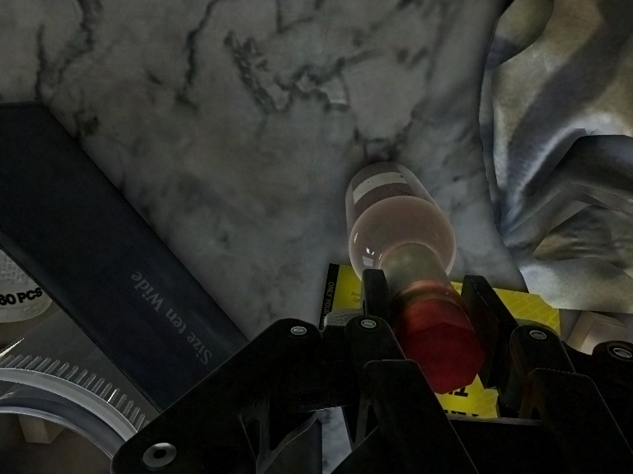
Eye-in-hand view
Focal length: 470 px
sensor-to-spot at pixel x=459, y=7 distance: 26 centimetres
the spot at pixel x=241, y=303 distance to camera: 33 centimetres
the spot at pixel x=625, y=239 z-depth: 25 centimetres
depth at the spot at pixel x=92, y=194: 28 centimetres
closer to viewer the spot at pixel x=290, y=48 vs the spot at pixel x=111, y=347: The spot at pixel x=111, y=347
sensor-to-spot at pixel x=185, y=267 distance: 32 centimetres
